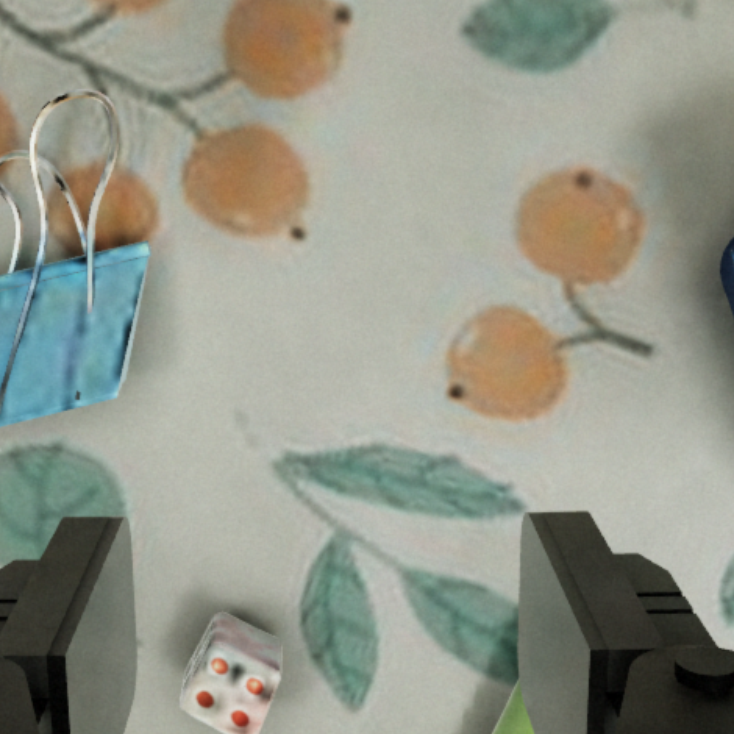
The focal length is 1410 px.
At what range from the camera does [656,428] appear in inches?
10.77

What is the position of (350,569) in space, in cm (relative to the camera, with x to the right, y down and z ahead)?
(-0.3, 4.0, 27.7)

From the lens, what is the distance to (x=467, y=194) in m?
0.262

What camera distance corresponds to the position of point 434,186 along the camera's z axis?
0.261 m

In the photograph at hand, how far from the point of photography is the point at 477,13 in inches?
10.02

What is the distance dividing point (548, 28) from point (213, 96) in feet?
0.203

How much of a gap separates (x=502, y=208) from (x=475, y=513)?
60mm

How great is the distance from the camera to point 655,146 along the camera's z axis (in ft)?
0.858

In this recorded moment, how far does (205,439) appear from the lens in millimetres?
269

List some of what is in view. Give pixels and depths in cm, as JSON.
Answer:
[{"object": "blue binder clip", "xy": [36, 344], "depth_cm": 25.3}]

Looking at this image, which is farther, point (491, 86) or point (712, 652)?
point (491, 86)

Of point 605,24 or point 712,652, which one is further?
point 605,24

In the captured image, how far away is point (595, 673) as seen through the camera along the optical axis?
120mm

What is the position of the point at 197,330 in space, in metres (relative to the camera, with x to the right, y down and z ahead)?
(-0.032, -0.007, 0.264)

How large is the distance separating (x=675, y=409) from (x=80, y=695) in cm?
17.2

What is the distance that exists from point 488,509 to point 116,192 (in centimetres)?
9.4

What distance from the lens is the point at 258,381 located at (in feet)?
0.877
